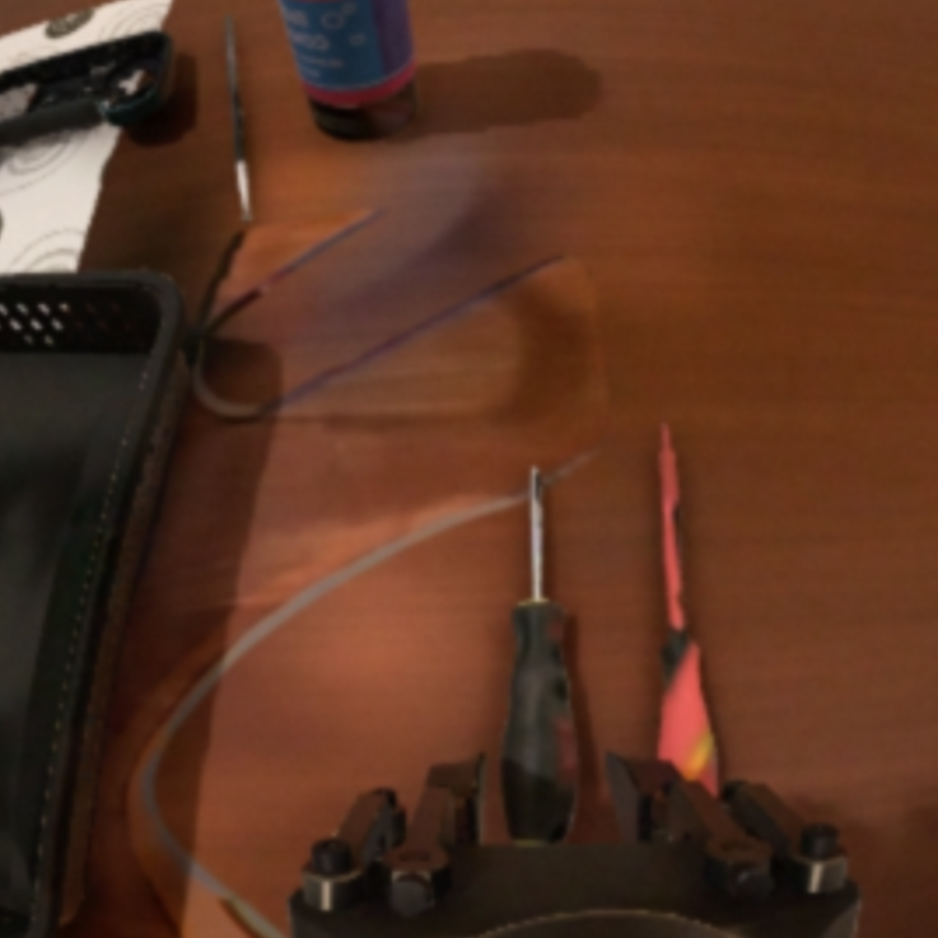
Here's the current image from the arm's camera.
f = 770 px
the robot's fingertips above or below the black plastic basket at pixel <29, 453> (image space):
below
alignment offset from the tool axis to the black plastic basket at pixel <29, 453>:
left 20.9 centimeters, up 10.3 centimeters
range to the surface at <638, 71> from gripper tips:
33.2 centimeters
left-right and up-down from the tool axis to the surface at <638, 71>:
right 5.5 centimeters, up 30.4 centimeters
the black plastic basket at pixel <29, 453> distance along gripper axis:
5.5 centimeters
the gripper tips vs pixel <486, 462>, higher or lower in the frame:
lower
